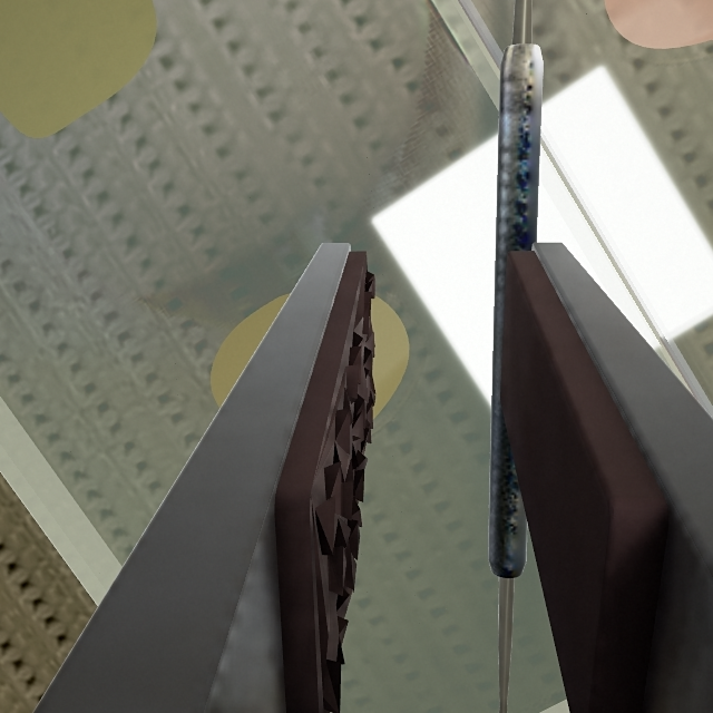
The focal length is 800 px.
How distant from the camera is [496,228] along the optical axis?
113mm

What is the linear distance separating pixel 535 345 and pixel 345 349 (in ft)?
0.055

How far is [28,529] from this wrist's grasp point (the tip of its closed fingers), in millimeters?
85

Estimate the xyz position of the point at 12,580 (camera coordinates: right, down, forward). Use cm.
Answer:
(-6.0, 3.9, 13.9)

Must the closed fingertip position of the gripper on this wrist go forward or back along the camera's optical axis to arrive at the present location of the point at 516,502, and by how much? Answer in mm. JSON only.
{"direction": "forward", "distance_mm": 21}

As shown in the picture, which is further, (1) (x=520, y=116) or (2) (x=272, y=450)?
(1) (x=520, y=116)

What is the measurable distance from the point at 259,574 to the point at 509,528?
0.084 m

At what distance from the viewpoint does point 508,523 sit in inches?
4.64

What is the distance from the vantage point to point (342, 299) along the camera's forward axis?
76 mm

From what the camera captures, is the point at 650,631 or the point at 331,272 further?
the point at 331,272

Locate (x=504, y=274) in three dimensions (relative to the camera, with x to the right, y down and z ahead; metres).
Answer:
(0.021, -0.011, 0.112)

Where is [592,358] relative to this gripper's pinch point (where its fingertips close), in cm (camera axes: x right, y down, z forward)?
(0.8, 0.4, -3.6)

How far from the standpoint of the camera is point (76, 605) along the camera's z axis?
5.47 inches

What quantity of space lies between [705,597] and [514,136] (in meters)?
0.083

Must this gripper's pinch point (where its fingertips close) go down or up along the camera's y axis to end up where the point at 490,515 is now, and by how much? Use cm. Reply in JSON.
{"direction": "down", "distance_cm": 2.7}

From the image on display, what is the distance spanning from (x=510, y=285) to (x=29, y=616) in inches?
4.15

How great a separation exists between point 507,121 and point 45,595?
0.109m

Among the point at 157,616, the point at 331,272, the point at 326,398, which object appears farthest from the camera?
the point at 331,272

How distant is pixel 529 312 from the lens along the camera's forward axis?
0.073m

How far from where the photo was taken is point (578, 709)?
1.99 inches

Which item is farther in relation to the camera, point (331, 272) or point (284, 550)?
point (331, 272)

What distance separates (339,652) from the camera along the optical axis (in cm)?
5.5

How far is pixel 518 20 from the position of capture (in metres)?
0.107

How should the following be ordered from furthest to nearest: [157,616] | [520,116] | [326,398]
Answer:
[520,116], [326,398], [157,616]

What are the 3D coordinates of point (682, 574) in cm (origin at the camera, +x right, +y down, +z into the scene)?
(1.6, 1.1, 4.0)

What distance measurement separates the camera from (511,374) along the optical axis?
8.7cm

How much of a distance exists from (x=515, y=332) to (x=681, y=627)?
4.6 centimetres
